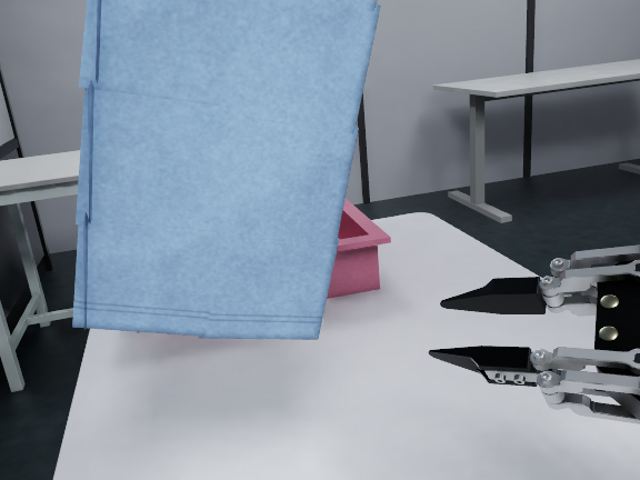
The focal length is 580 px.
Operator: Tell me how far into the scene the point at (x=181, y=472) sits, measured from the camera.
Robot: 478 mm
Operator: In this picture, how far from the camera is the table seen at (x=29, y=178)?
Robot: 1893 mm
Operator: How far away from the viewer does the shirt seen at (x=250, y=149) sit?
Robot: 352 mm
